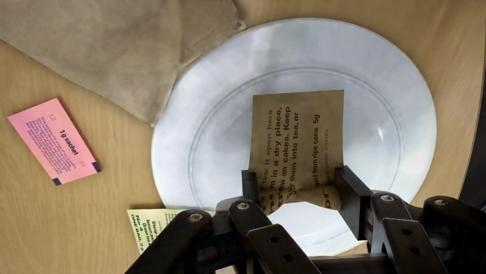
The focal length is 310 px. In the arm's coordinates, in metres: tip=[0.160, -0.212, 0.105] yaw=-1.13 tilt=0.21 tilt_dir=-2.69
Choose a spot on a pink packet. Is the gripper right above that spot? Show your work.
Pink packet: at (42, 139)
Where the gripper would land: (284, 155)
Offset right in the image ≈ -0.146 m
Offset up in the image ≈ 0.016 m
Image right, in the arm's axes = (cos(yaw), sin(yaw)) = (cos(-1.13), sin(-1.13)) = (0.427, -0.904)
Image up, in the arm's axes = (-sin(yaw), cos(yaw)) = (0.904, 0.427)
Move = offset right × image right + offset up × image up = -0.146 × (0.427, -0.904) + 0.016 × (0.904, 0.427) = (-0.048, 0.139) m
Target = tip + move = (0.160, -0.212) + (-0.048, 0.139) = (0.112, -0.073) m
Length of the move = √((-0.048)² + 0.139²) = 0.147 m
Lined up (within 0.02 m)? 0.147 ≥ 0.02, so no
